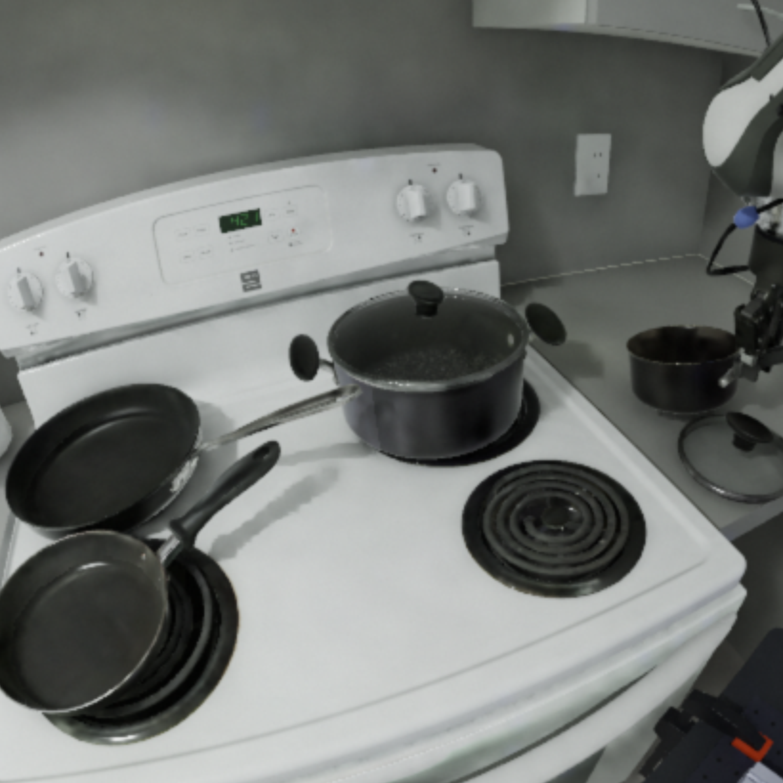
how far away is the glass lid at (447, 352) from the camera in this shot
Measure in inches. About 22.9 inches from the camera.
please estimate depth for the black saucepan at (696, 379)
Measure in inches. Roughly 25.0 inches from the viewpoint.
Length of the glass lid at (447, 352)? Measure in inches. I'd guess 9.0 inches.
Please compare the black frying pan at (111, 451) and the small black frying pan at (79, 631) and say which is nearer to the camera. I'd say the small black frying pan.
